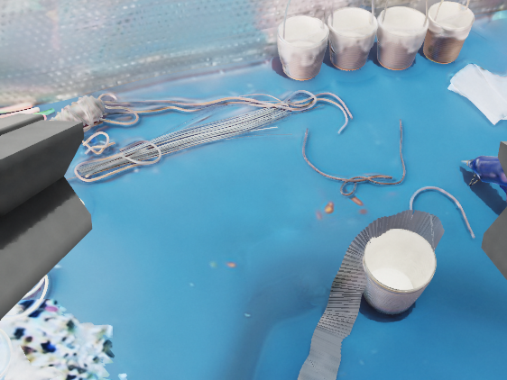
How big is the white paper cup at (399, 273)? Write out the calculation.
Real span ≈ 9.0 cm
Edges: (399, 228), (399, 313)
Apparent span = 313 - 228 = 85 px
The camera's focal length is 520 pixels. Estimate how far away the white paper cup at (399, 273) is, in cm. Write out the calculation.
Depth = focal length * real span / apparent span = 520 * 9.0 / 85 = 55.1 cm
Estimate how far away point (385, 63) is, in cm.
80.1
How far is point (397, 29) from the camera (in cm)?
81.3
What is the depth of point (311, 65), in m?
0.764
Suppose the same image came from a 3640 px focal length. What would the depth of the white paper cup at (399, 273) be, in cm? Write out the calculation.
Depth = focal length * real span / apparent span = 3640 * 9.0 / 85 = 385.4 cm
